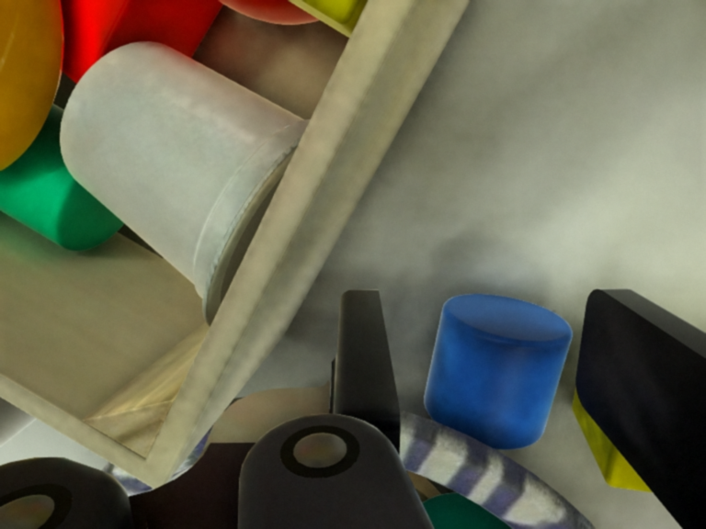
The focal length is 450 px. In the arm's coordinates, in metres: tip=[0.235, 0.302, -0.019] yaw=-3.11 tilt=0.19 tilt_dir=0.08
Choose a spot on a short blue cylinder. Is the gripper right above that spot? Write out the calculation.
Short blue cylinder: at (482, 376)
Where the gripper would land: (467, 278)
Error right in the image ≈ 0.003 m
Error up in the image ≈ -0.013 m
Image right, in the arm's axes = (cos(yaw), sin(yaw)) = (cos(-3.11), sin(-3.11)) = (-1.000, -0.032)
Image up, in the arm's axes = (-sin(yaw), cos(yaw)) = (0.032, -1.000)
Move = error right × image right + error up × image up = 0.003 × (-1.000, -0.032) + (-0.013) × (0.032, -1.000) = (-0.003, 0.013) m
New position = tip + move = (0.235, 0.302) + (-0.003, 0.013) = (0.232, 0.315) m
Distance to move = √((-0.003)² + 0.013²) = 0.013 m
Lined up (within 0.02 m)? 0.013 < 0.02, so yes
